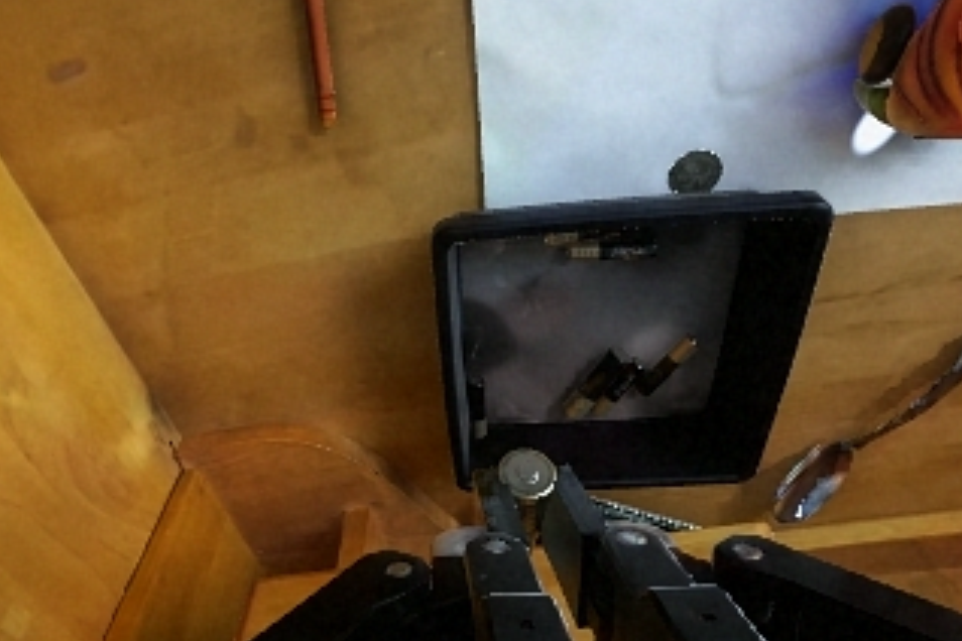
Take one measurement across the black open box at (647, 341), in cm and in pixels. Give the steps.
Real span ≈ 17.3 cm
Edges: (439, 356), (804, 331)
Apparent span = √((804 − 439)² + (356 − 331)²) = 366 px
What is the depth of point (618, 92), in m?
0.30
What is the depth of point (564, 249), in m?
0.34
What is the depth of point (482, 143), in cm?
31.8
